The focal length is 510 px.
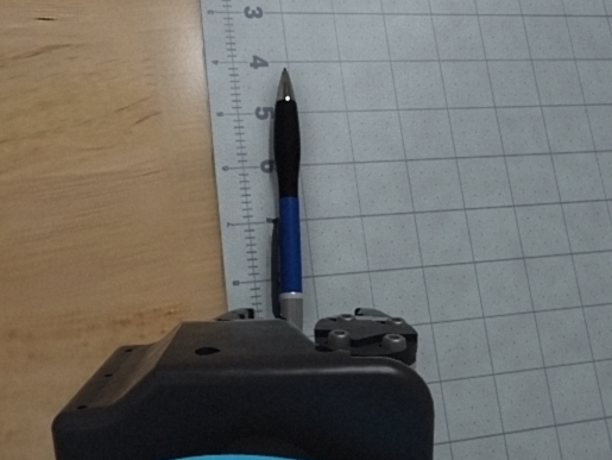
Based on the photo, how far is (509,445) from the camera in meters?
0.218

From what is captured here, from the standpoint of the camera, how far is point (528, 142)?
258 millimetres

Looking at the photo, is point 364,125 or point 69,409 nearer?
point 69,409

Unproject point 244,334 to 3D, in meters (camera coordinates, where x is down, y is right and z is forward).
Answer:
(0.020, -0.012, 0.096)

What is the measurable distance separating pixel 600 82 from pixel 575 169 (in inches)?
2.08

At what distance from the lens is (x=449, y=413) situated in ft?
0.712

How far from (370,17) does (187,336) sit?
0.212 m

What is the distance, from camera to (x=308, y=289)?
0.718 ft

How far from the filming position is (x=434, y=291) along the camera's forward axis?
229mm

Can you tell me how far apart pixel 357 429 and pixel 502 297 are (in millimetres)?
173

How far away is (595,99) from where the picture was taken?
0.272m

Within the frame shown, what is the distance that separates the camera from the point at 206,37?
239mm

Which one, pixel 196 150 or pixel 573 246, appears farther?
pixel 573 246

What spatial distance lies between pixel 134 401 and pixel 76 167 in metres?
0.161

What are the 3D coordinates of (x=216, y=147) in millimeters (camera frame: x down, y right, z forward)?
(-36, -39, 227)

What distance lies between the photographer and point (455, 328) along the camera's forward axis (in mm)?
227
